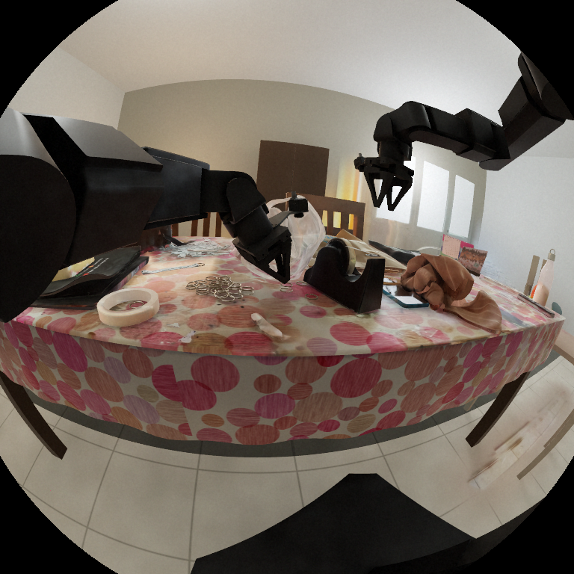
(1) Between the surface at <385, 129> and the pale pink bottle near <546, 273>, which is nearer the lens?
A: the surface at <385, 129> B: the pale pink bottle near <546, 273>
Solution: A
(2) Which sits closer to the camera, the crumpled pink-brown cloth near <436, 287> or the pale pinkish scrap near <270, 330>, in this frame?
A: the crumpled pink-brown cloth B: the pale pinkish scrap
Solution: B
(3) camera distance: the surface at <402, 176> less than the masking tape roll near <119, 321>?
A: Yes B: No
Solution: B
(4) depth of the black tape dispenser near <334, 277>
A: 41.3 centimetres B: 268.3 centimetres C: 77.1 centimetres D: 143.8 centimetres
Solution: A
(5) Straight-line distance, the crumpled pink-brown cloth near <436, 287> to the pale pink bottle near <546, 273>?
A: 71.9 centimetres B: 27.0 centimetres C: 44.1 centimetres
Solution: A
(6) What is the true 3D distance from the black tape dispenser near <334, 277> to the pale pinkish scrap near <270, 330>?
A: 18.3 centimetres B: 11.7 centimetres
Solution: A
(7) From where the camera stands, is the surface at <352, 480> or the surface at <155, 188> closer?
A: the surface at <352, 480> B: the surface at <155, 188>
Solution: B
